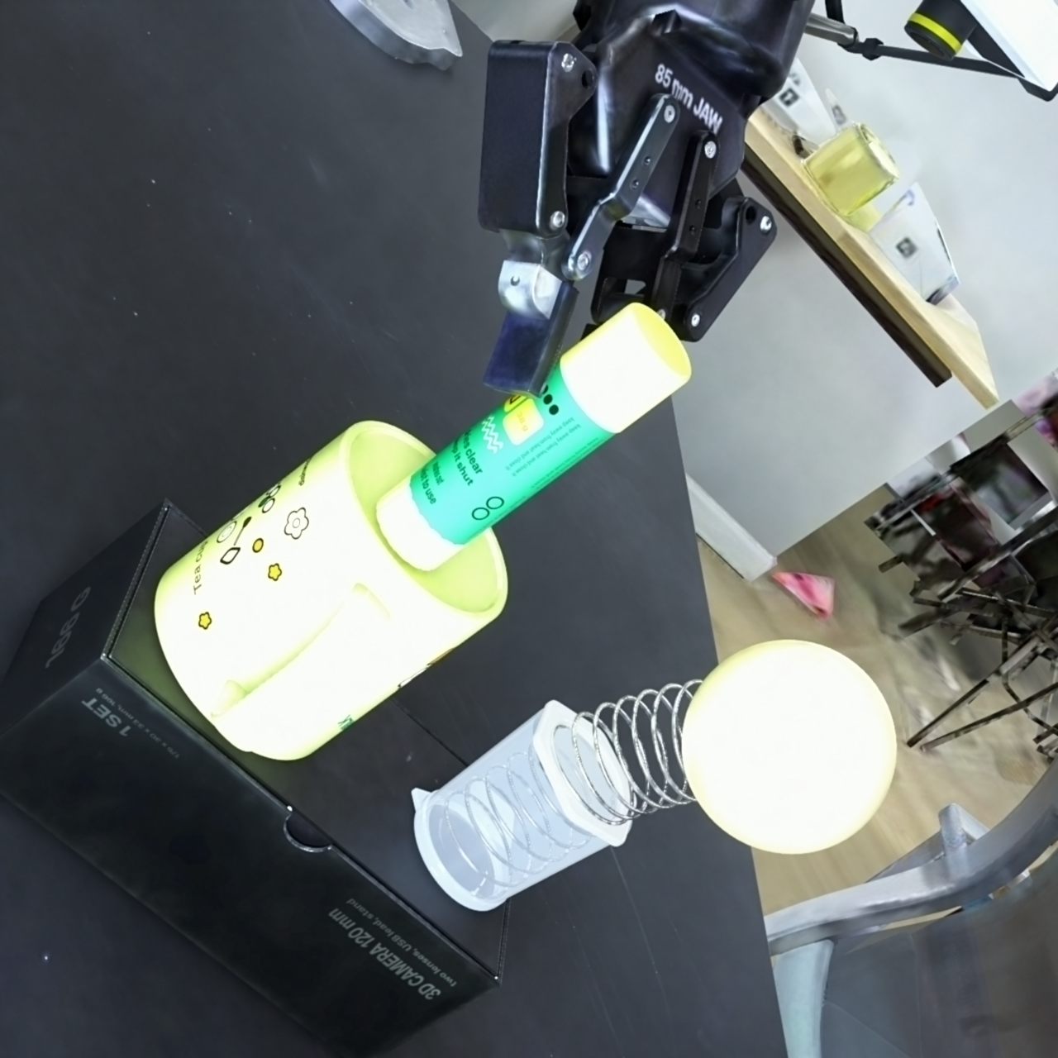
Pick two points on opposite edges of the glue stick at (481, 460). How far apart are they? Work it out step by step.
True size ≈ 3.0 cm
Edges: (462, 434), (517, 506)
Apparent size = √((517 - 462)² + (506 - 434)²) = 91 px
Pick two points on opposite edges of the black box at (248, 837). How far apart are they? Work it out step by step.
True size ≈ 21.8 cm
Edges: (47, 596), (414, 1036)
Apparent size = √((414 - 47)² + (1036 - 596)²) = 573 px
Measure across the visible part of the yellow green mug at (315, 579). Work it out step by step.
True size ≈ 8.2 cm
Edges: (255, 500), (398, 689)
Apparent size = √((398 - 255)² + (689 - 500)²) = 237 px
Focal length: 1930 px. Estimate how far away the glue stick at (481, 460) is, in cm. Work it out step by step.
Distance = focal length · true size / apparent size = 1930 · 3.0 / 91 = 63.6 cm
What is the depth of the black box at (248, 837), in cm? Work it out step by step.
Distance = focal length · true size / apparent size = 1930 · 21.8 / 573 = 73.4 cm
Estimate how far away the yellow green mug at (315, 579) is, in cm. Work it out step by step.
Distance = focal length · true size / apparent size = 1930 · 8.2 / 237 = 66.8 cm
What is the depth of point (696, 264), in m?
0.670
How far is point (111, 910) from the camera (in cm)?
69.6
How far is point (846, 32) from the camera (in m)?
0.696
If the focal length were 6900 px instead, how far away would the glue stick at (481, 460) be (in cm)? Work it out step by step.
Distance = focal length · true size / apparent size = 6900 · 3.0 / 91 = 227.5 cm
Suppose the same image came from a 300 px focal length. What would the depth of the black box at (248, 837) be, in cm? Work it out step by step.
Distance = focal length · true size / apparent size = 300 · 21.8 / 573 = 11.4 cm
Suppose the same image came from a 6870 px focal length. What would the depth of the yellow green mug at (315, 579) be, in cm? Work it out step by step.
Distance = focal length · true size / apparent size = 6870 · 8.2 / 237 = 237.7 cm
